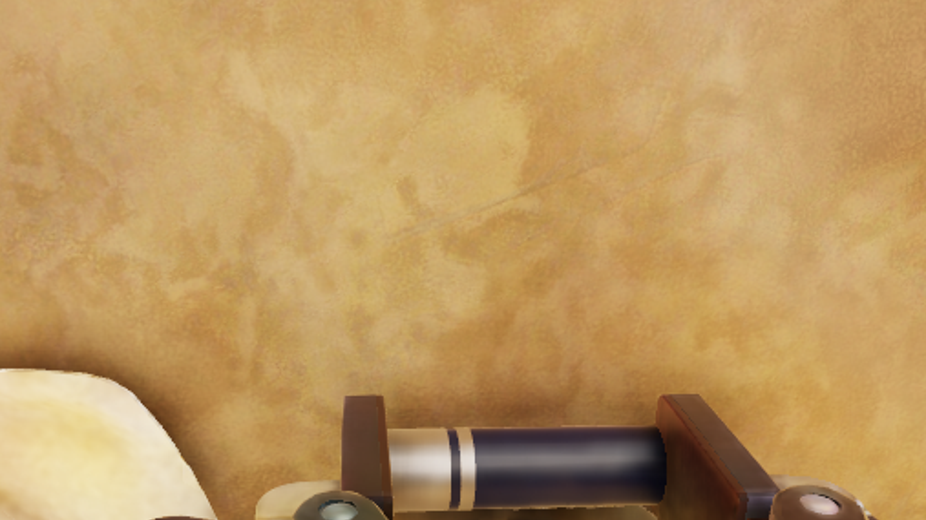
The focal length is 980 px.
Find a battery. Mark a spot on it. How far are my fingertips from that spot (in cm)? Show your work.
Where the fingertips would meet: pixel (516, 439), depth ~ 17.3 cm
Battery: pixel (488, 462), depth ~ 16.2 cm
Forward = object depth - fingertip depth = 16.2 - 17.3 = -1.1 cm
Right of the fingertips ~ -0.6 cm
Down from the fingertips ~ 0.3 cm
Straight-line distance = sqrt(forward**2 + right**2 + down**2) = sqrt((-1.1)**2 + (-0.6)**2 + 0.3**2) = 1.3 cm
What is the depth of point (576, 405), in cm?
18.3
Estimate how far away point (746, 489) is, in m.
0.14
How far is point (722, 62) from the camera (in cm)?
16.1
